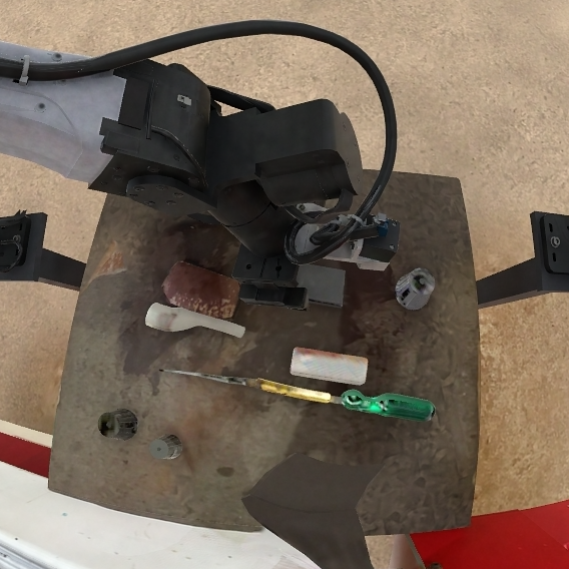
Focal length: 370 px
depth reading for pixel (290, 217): 307 mm
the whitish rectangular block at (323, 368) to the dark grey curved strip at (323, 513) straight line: 219 mm
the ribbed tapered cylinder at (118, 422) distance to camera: 403 mm
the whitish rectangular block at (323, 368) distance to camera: 447 mm
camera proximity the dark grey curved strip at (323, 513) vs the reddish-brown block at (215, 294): the dark grey curved strip
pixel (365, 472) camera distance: 278 mm
